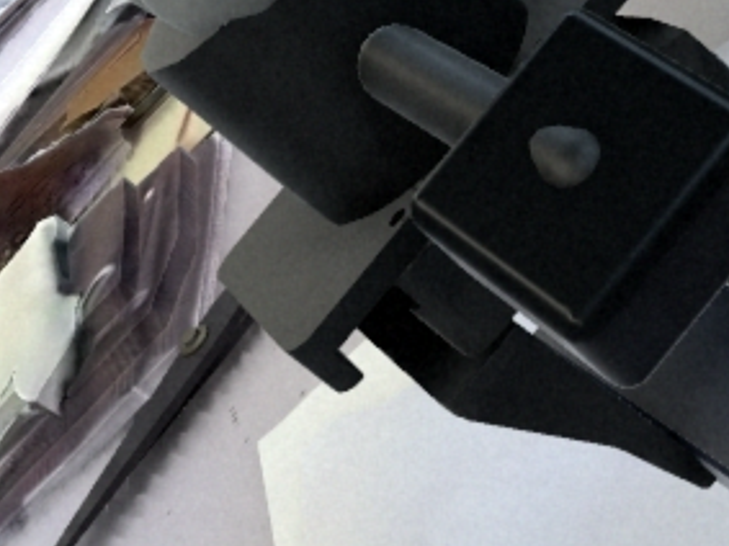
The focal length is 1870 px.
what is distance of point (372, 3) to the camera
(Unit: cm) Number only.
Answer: 32.1
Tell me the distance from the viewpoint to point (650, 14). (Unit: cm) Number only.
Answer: 71.6
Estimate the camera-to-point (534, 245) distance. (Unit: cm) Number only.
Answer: 26.4
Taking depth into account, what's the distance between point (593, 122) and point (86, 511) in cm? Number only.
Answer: 56.1
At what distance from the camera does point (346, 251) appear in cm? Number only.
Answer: 33.9
